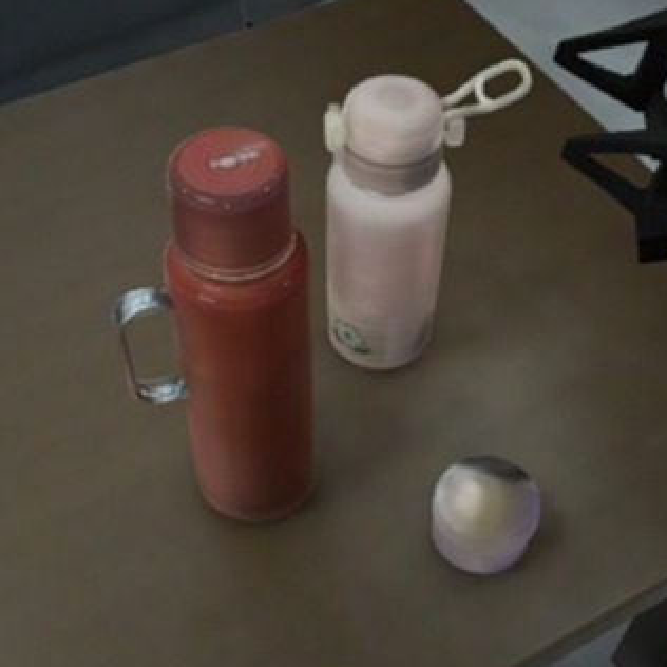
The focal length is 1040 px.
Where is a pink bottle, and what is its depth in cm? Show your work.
Pixel: (397, 288)
Endpoints: (327, 264), (441, 264)
Apparent size = 441 - 327 = 114 px
Actual size ≈ 7.9 cm
Distance = focal length × actual size / apparent size = 1040 × 7.9 / 114 = 72.1 cm
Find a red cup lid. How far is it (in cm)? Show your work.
Pixel: (237, 224)
Endpoints: (225, 128), (236, 280)
Apparent size = √((236 - 225)² + (280 - 128)²) = 152 px
Actual size ≈ 7.5 cm
Distance = focal length × actual size / apparent size = 1040 × 7.5 / 152 = 51.3 cm
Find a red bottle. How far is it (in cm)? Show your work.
Pixel: (262, 391)
Endpoints: (126, 381), (311, 371)
Apparent size = √((311 - 126)² + (381 - 371)²) = 185 px
Actual size ≈ 10.9 cm
Distance = focal length × actual size / apparent size = 1040 × 10.9 / 185 = 61.3 cm
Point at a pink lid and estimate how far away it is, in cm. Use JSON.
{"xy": [387, 157], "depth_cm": 63.6}
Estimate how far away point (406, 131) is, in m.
0.63
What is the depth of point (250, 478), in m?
0.67
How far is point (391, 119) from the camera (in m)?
0.63
